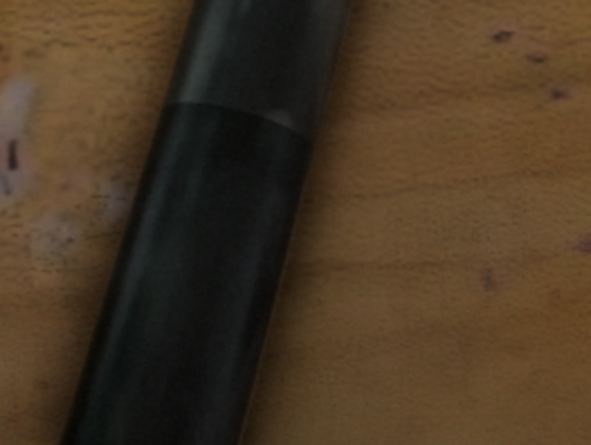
Input: Estimate the distance between the camera and the point at (32, 120). Give it in mm.
Output: 235 mm.
Input: Distance of the point at (455, 176) from the lens (mm)?
Output: 240 mm.
Input: How far back from the lens is the point at (176, 126) (mm)?
Output: 224 mm.
Input: Is the point at (464, 111) nearer than 100 mm to the camera or not? Reply YES or NO.
Output: NO.
Input: What's the camera's distance to the point at (367, 383) (mm)?
Output: 228 mm.
Input: Depth to the point at (574, 183), please. Give it in mm.
Output: 242 mm.
Input: Please compute the straight-line distance between the point at (455, 176) and the point at (32, 120). Give it in mm.
Output: 102 mm.
Input: distance from camera to the point at (210, 284) (mm)?
Output: 213 mm.
